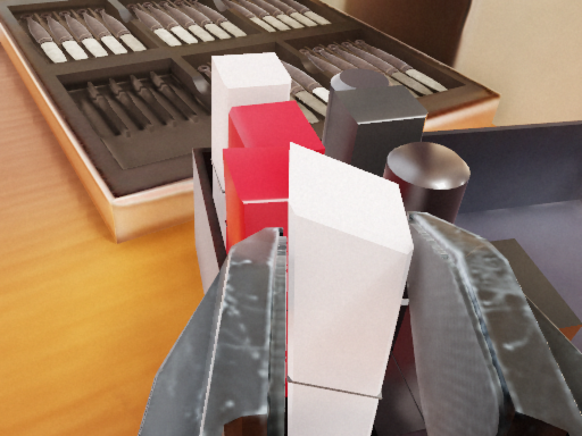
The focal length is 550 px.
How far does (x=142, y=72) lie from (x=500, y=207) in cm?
20.1

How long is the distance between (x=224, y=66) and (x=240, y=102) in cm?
1.3

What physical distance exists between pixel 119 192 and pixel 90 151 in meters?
0.03

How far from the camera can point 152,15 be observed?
1.239 feet

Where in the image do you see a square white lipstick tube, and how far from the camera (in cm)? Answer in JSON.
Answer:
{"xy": [326, 299], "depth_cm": 9.6}

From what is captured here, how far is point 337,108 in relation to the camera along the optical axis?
160 millimetres

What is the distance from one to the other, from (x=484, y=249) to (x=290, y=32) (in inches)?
12.14

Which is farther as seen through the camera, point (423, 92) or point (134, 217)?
point (423, 92)

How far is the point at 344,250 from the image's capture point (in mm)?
89

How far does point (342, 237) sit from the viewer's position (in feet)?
0.29

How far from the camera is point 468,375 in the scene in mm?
65

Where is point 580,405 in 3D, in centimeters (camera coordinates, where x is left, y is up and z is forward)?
(-3.2, -2.1, 6.1)

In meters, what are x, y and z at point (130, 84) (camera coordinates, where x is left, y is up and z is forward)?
(0.088, 0.073, 0.300)

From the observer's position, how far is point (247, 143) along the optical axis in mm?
138

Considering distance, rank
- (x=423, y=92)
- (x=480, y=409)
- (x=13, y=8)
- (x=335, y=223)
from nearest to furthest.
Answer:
(x=480, y=409) → (x=335, y=223) → (x=423, y=92) → (x=13, y=8)

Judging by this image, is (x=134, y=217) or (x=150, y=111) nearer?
(x=134, y=217)

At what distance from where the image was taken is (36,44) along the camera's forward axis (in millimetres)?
330

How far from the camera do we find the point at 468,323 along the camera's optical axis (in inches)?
2.56
